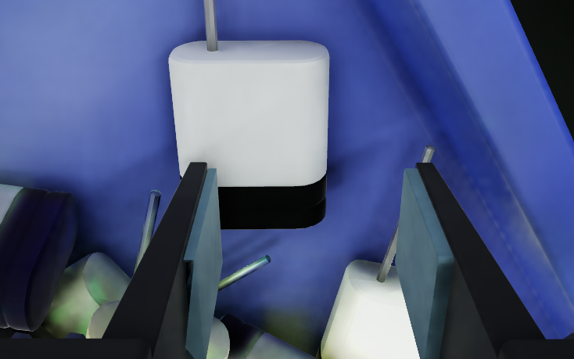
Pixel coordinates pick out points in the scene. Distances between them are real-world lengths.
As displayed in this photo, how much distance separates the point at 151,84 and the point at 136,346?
0.09m

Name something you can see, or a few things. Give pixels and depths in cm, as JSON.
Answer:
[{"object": "white cap", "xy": [280, 84], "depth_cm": 14.1}]

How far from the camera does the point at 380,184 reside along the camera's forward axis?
17.5 cm

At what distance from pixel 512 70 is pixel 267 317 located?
0.12 metres

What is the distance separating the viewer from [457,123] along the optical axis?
5.74 inches

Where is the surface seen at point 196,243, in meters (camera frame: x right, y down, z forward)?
(-0.018, 0.012, 0.116)

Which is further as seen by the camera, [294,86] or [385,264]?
[385,264]

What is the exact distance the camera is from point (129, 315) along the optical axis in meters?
0.10

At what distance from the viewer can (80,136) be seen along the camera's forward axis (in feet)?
0.55

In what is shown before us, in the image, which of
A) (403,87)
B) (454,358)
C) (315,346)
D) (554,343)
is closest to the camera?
(554,343)

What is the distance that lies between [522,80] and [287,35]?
6.0 cm

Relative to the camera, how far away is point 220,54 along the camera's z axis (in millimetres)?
144

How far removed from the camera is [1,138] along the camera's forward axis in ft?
0.55

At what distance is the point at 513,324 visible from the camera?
9.4 cm

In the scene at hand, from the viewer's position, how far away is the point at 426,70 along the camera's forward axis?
0.463ft

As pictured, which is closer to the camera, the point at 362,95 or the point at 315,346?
the point at 362,95

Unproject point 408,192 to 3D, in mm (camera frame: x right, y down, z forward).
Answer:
(28, 3, 139)

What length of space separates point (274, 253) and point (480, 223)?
6.4 centimetres
